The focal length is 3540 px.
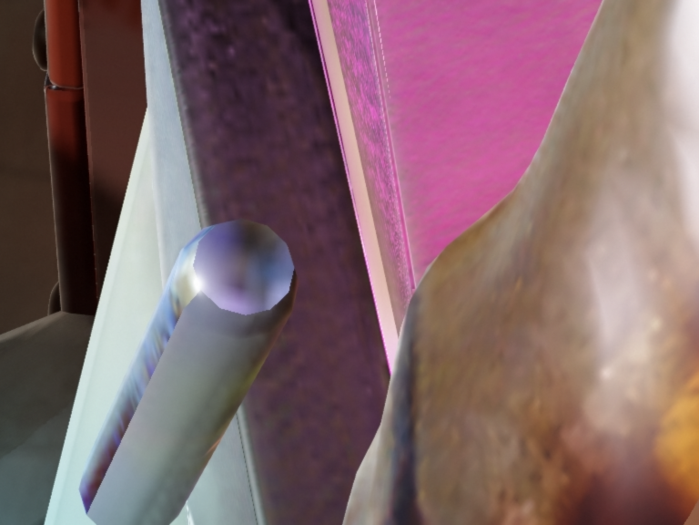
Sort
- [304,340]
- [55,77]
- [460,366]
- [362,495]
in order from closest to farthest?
[460,366] → [362,495] → [304,340] → [55,77]

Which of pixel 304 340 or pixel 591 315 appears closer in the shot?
pixel 591 315

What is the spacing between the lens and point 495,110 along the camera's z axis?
615mm

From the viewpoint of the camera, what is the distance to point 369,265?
0.67 m

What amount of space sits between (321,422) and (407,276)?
0.04 m

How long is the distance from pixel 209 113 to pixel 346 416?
2.70 inches

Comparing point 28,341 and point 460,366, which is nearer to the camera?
point 460,366

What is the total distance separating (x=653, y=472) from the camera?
47.1cm

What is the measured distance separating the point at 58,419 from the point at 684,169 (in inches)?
31.00

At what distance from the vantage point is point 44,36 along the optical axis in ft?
4.80

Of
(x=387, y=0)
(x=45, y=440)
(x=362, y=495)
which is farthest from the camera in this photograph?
(x=45, y=440)

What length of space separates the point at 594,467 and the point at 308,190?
8.54 inches

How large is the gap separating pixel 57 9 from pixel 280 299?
784 millimetres

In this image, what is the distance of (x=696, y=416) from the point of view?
1.531 ft

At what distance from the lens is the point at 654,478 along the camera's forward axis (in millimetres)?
471

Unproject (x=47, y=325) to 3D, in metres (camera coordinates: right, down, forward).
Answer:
(-0.118, 0.025, 1.381)

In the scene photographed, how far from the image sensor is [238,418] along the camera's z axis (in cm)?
66.9

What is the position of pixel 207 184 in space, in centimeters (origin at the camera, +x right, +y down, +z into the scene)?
(-2.7, -1.5, 68.7)

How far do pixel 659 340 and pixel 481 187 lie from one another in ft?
0.48

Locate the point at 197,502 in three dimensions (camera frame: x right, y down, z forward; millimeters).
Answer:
(-31, 48, 711)

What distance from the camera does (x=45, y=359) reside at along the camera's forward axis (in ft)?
4.37

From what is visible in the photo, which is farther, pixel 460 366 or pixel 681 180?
pixel 460 366

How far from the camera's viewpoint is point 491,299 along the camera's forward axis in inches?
19.49
